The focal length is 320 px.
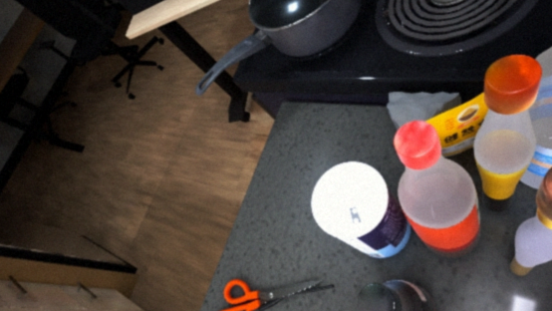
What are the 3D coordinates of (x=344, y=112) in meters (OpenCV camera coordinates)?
(0.122, -0.077, 0.559)

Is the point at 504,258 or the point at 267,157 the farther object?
the point at 267,157

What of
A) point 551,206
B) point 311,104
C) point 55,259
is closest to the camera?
point 551,206

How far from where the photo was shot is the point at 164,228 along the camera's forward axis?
1.961 metres

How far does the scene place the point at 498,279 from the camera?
1.141 feet

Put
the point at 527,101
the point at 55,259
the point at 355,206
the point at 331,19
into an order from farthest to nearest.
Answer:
1. the point at 55,259
2. the point at 331,19
3. the point at 355,206
4. the point at 527,101

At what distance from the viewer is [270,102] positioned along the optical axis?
71.2 cm

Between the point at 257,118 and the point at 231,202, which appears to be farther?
the point at 257,118

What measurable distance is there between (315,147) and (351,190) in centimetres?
22.5

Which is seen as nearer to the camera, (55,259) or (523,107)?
(523,107)

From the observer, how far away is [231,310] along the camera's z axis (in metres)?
0.499

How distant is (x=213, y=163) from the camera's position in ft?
6.477

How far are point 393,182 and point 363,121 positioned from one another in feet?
0.408

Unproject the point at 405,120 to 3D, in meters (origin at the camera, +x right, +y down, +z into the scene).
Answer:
(0.170, -0.046, 0.411)

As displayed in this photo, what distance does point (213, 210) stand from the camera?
1.811 metres

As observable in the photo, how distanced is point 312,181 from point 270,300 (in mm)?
198

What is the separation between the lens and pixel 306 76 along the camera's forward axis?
1.835ft

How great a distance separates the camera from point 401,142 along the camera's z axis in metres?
0.201

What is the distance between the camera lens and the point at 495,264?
35.5cm

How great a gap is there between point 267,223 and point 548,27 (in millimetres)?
480

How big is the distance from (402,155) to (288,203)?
0.356 m

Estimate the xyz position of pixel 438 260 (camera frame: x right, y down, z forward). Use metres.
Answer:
(0.207, 0.133, 0.387)

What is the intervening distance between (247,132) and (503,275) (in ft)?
5.475
